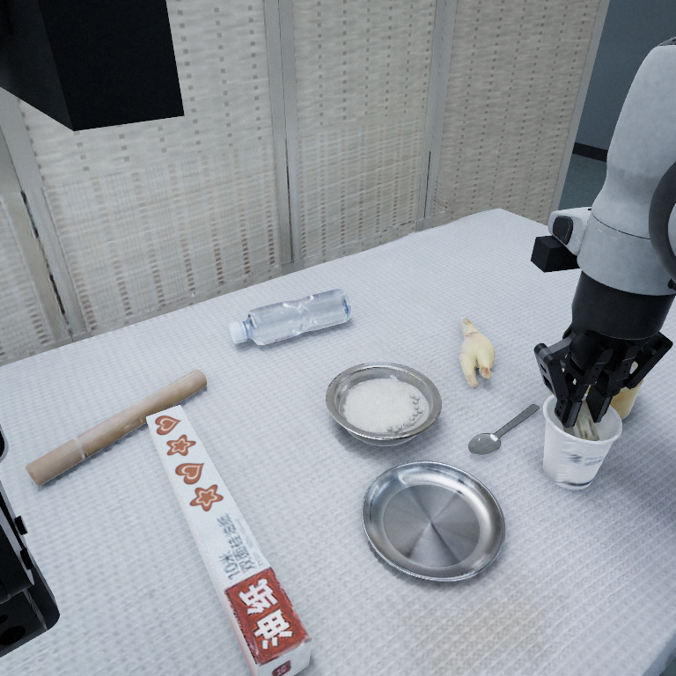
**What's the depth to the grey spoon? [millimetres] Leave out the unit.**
623

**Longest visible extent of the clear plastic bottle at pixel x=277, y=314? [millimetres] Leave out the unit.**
161

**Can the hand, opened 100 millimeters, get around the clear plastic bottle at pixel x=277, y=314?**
Yes

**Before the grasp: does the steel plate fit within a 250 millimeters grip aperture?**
Yes

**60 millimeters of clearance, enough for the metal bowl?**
No

